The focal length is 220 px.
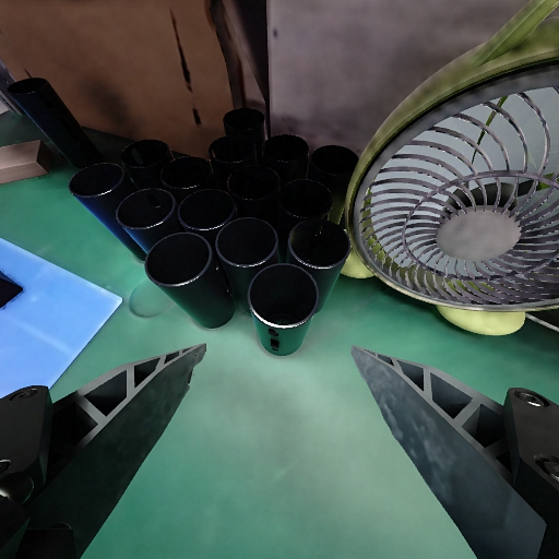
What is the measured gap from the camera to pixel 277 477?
0.637ft

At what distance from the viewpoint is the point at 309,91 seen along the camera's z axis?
269mm

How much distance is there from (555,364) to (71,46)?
0.776 metres

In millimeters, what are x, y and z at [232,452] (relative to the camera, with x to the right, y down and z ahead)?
(-44, 161, 202)

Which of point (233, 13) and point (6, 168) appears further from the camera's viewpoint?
point (6, 168)

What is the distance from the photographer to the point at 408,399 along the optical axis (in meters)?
0.069

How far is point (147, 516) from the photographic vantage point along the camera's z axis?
182 millimetres

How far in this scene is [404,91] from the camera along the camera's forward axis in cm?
23.4

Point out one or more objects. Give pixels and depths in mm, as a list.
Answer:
- black tube [290, 302]: 230 mm
- beige block [38, 163]: 373 mm

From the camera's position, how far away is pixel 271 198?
0.208m

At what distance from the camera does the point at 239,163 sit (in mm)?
230

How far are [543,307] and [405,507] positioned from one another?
20.7cm

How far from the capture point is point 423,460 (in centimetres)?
6.3

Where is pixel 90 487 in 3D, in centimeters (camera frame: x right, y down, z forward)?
(-4.2, 4.6, 4.8)

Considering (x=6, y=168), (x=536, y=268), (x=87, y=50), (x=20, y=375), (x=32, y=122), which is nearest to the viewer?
(x=536, y=268)

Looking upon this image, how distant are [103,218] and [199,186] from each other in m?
0.110

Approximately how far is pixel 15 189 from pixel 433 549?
0.707 metres

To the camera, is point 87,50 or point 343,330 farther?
point 87,50
